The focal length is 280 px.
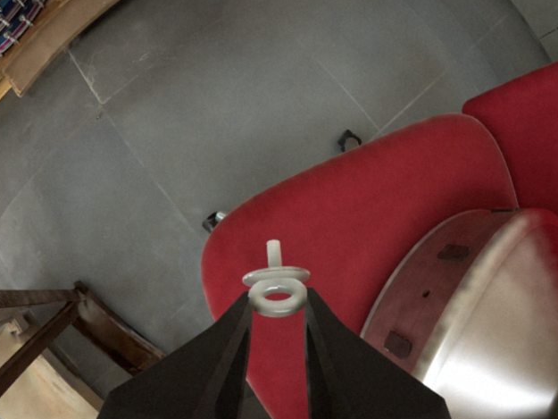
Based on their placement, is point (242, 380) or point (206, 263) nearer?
point (242, 380)

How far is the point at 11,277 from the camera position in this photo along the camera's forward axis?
530 mm

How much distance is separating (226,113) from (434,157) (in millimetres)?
543

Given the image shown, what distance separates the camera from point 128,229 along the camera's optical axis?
61.3 cm

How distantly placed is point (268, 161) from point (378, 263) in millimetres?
484

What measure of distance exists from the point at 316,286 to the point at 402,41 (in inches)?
37.65

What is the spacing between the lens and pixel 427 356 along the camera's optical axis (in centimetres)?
15.1

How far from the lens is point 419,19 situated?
0.816 meters

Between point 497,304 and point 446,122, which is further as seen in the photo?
point 446,122

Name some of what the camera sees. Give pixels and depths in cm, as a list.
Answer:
- small off-white ring peg (277, 280): 10.5 cm
- dark brown frame stand (99, 331): 57.5 cm

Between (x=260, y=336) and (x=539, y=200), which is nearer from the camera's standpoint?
(x=260, y=336)

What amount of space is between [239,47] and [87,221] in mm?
629

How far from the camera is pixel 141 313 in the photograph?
607mm

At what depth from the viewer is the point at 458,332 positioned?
149 millimetres

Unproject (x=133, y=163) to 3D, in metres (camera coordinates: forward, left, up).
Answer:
(0.623, 0.368, 0.118)

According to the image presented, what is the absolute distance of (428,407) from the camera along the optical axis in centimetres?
3.5

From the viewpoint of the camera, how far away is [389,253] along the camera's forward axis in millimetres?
248

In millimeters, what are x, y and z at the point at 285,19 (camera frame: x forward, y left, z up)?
(714, -19, 590)
